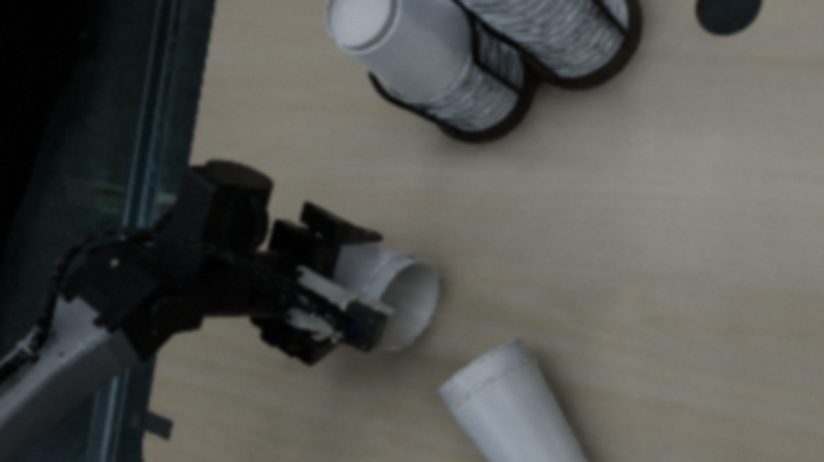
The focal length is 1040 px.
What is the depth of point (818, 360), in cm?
79.1
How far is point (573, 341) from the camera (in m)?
0.898
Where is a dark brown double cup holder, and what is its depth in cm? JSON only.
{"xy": [514, 117], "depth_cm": 93.0}
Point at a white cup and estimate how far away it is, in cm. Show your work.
Pixel: (514, 418)
Edge pixels: (487, 461), (564, 415)
Size in the image = sqrt((564 - 487)^2 + (461 - 415)^2) = 90 px
Actual size: about 7.4 cm
Distance = focal length * actual size / size in the image = 1040 * 7.4 / 90 = 85.5 cm
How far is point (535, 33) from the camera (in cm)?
80.7
